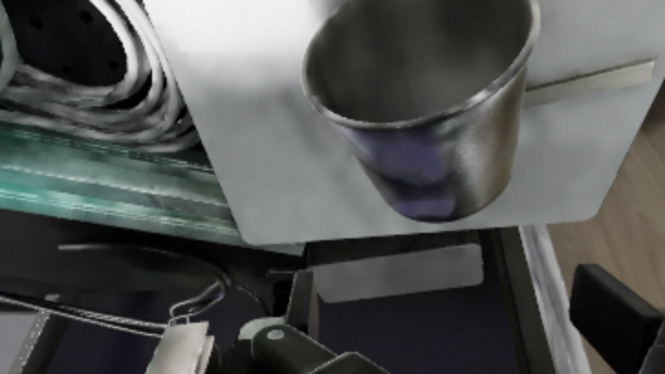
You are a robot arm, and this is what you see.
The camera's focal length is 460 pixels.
### How far left or right should I steer the arm to line up with the steel cup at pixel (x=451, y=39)? [m] Tell me briefly.
That's 0.006 meters right.

### Determine the left-right offset of the spot at pixel (x=314, y=76) from the fingertips. [m] Tell me briefly.
Around 0.044 meters left.

### What's the offset between my fingertips and the spot at pixel (x=577, y=121), per axis of my own frame? [m] Reply in plain English.
0.072 meters right, 0.048 meters up and 0.058 meters forward in the hand's frame.

### find the forward offset of the steel cup from the fingertips along the approach axis
[m] Tell me briefly.
0.032 meters more.

### For alignment with the steel cup, how much vertical motion in the tool frame does the gripper need? [m] Tell me briefly.
Move 0.082 meters up.

